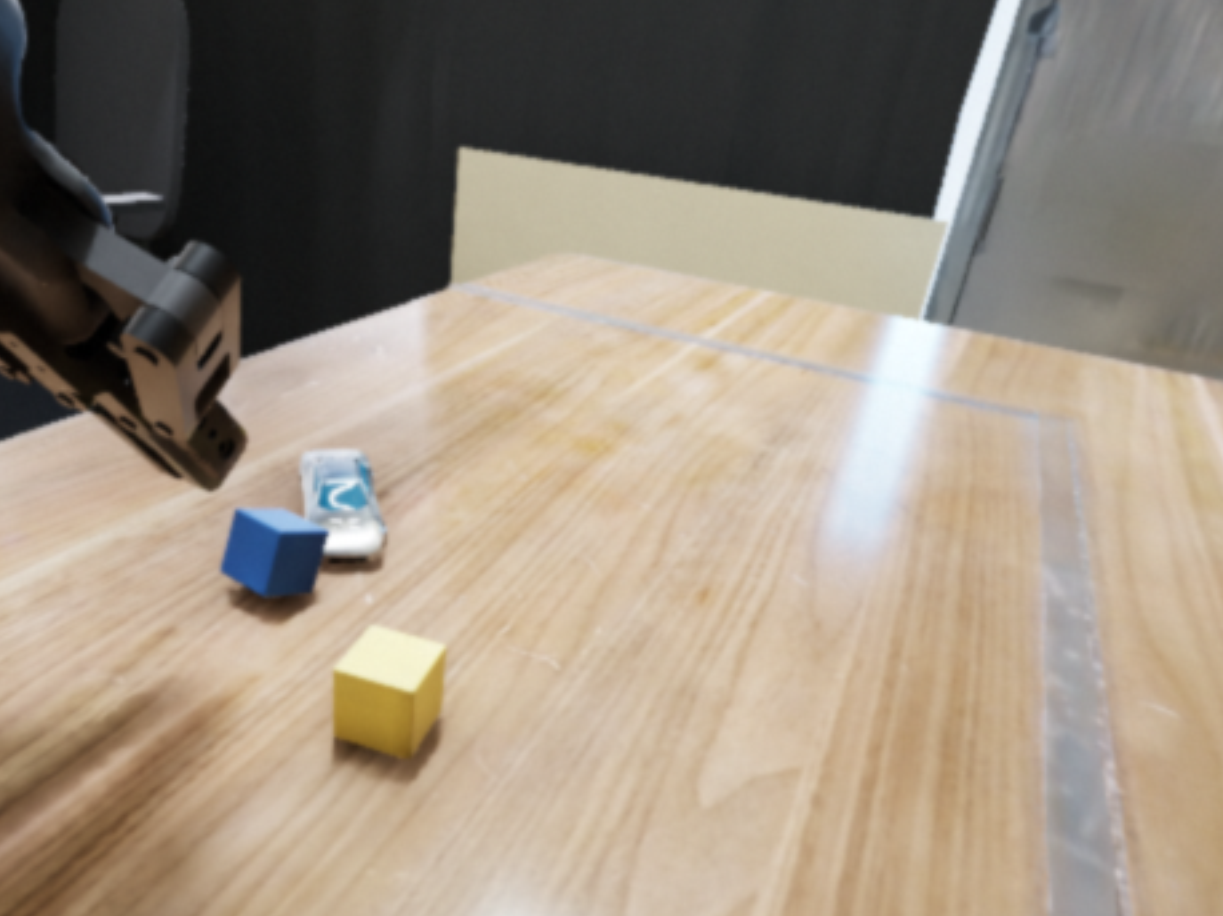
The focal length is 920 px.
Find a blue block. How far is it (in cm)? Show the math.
Position in the image: (249, 554)
Edges: (227, 541), (319, 565)
Span in the image = sqrt((319 - 227)^2 + (565 - 541)^2) = 95 px
True span ≈ 3.5 cm
Depth = focal length * true span / span in the image = 920 * 3.5 / 95 = 33.9 cm
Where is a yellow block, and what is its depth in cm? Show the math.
Position in the image: (399, 717)
Edges: (371, 747), (403, 633)
Span in the image = sqrt((403 - 371)^2 + (747 - 633)^2) = 118 px
True span ≈ 3.5 cm
Depth = focal length * true span / span in the image = 920 * 3.5 / 118 = 27.3 cm
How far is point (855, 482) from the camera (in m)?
0.491
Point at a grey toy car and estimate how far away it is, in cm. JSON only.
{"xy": [340, 484], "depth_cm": 39.0}
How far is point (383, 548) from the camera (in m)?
0.381
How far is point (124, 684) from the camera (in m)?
0.296
